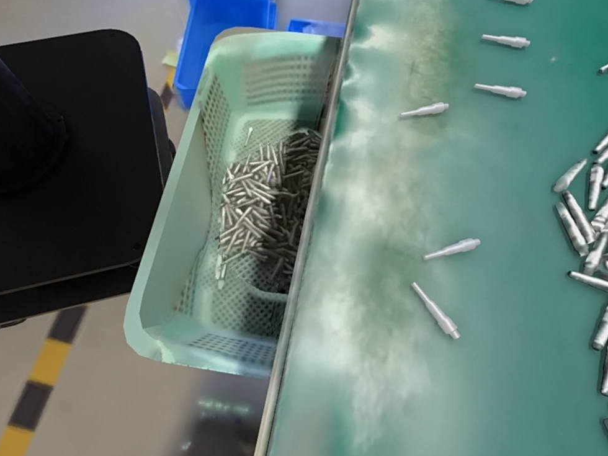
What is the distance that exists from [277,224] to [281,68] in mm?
156

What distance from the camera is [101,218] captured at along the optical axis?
50.8cm

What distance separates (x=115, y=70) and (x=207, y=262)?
1.848 ft

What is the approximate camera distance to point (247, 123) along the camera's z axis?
358mm

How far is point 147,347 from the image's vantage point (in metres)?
0.194

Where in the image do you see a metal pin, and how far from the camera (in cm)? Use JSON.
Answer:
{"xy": [584, 226], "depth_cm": 16.3}

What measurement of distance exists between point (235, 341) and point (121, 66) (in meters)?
0.654

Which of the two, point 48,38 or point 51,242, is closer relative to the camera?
point 51,242

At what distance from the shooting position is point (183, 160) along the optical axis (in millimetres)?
251

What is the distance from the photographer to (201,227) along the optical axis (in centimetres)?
28.5

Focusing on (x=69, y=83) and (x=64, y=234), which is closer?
(x=64, y=234)

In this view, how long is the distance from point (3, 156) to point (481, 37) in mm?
613

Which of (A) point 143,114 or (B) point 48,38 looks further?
(B) point 48,38

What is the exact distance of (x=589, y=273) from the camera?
0.156 meters

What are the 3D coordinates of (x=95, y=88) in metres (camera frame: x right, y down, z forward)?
(-0.404, -0.268, 0.612)

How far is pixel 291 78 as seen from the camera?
34.0cm

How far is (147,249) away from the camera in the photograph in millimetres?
219

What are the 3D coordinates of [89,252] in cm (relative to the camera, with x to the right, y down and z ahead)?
(-33.6, 3.8, 48.4)
